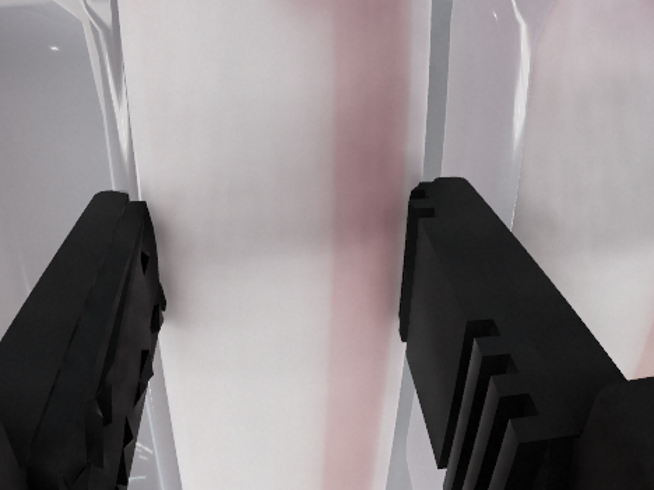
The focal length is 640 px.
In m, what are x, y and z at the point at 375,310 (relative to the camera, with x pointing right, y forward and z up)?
(0.005, 0.068, -0.007)

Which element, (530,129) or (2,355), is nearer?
(2,355)

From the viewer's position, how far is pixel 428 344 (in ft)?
0.19

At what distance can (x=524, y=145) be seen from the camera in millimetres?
65

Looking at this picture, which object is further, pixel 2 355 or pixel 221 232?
pixel 221 232

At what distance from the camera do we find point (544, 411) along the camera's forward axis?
0.04 metres

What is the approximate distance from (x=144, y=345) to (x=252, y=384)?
0.02 metres

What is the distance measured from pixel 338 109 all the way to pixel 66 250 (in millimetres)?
27

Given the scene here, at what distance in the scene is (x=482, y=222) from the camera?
0.06 meters

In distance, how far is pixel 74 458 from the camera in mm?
36

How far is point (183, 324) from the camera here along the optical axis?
68mm

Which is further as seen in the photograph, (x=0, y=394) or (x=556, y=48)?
(x=556, y=48)

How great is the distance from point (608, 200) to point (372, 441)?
0.04 metres

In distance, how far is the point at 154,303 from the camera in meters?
0.07

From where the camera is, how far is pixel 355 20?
52 mm

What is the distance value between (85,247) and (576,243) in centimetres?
5.0

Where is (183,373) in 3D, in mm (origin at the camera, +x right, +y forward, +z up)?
(-16, 72, -15)

